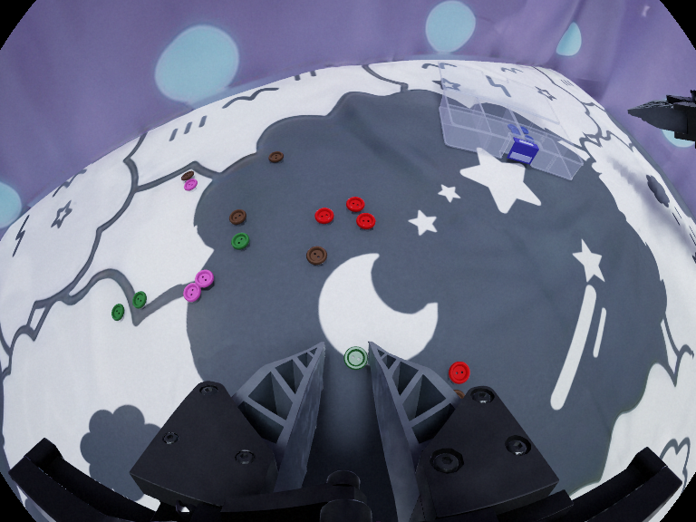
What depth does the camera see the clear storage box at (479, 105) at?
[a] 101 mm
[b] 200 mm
[b]
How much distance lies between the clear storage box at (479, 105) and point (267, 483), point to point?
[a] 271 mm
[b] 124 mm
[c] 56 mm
[a]
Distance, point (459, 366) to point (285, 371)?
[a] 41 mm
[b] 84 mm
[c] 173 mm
[b]
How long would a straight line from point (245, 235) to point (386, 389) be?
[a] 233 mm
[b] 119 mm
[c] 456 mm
[b]
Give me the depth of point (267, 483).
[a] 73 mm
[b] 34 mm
[b]
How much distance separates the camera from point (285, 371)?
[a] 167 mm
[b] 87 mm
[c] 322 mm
[b]
